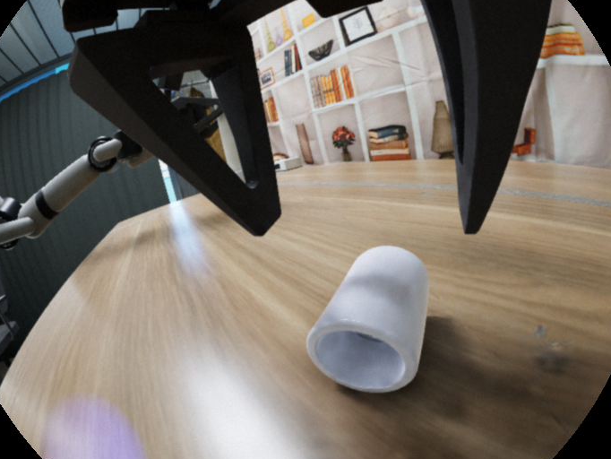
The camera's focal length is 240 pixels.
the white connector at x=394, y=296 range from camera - 6 cm
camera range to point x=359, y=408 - 6 cm
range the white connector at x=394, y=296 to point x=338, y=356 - 3 cm
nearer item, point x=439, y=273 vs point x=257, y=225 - Point x=257, y=225
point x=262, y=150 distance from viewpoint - 8 cm
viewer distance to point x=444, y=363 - 6 cm
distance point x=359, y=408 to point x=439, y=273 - 8 cm
